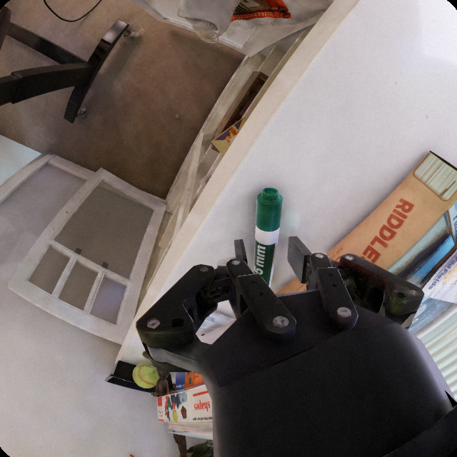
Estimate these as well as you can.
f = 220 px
**Which way, up or down in the wrist camera picture, should the jaws move so they point straight at point 300,226?**
up

**Which way, up or down in the wrist camera picture, should the jaws move so they point straight at point 423,327?**
down

**camera to point 221,245 distance pls
Measure in millimetres.**
184

**Which side of the fingers is point 300,226 on, and how far over (millimetres)?**
right 30

**is the gripper right of point 221,245**
yes

**Camera distance of point 423,327 (millimetres)?**
248

